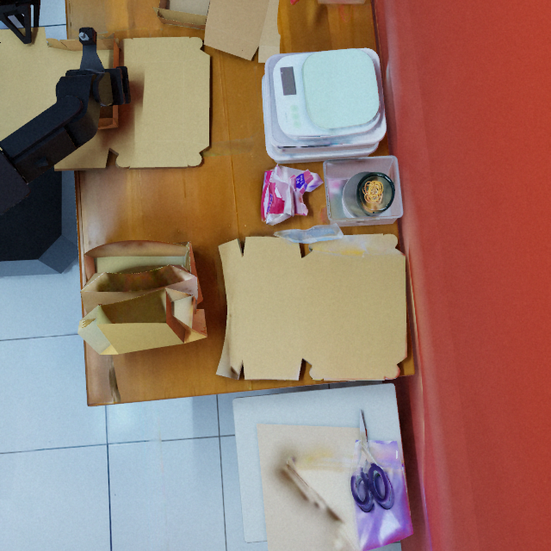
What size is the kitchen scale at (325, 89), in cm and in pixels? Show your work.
Real span: about 17.8 cm
Edges: (275, 99), (377, 88)
Apparent span = sqrt((377 - 275)^2 + (99 - 88)^2) = 103 px
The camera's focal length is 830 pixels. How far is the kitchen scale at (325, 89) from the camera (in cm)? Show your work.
Depth = focal length * real span / apparent span = 830 * 17.8 / 103 = 143.4 cm
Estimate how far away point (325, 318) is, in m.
1.513
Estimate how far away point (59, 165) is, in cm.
159.4
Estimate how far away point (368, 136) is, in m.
1.463
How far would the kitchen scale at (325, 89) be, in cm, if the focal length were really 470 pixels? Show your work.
Depth = focal length * real span / apparent span = 470 * 17.8 / 103 = 81.2 cm
